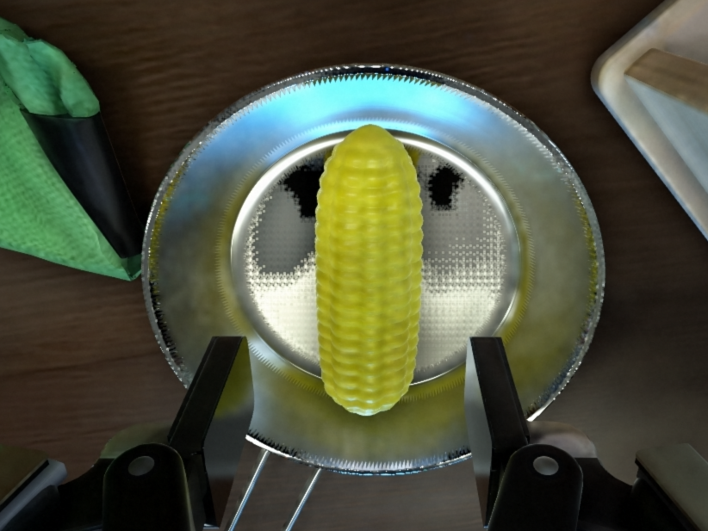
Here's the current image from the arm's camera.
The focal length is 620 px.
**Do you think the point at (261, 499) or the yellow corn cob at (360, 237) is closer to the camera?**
yellow corn cob at (360, 237)

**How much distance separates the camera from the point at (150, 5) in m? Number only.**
0.177

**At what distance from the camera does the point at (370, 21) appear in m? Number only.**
0.174

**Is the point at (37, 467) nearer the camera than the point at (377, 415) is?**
Yes

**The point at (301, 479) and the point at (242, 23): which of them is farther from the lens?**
point at (301, 479)

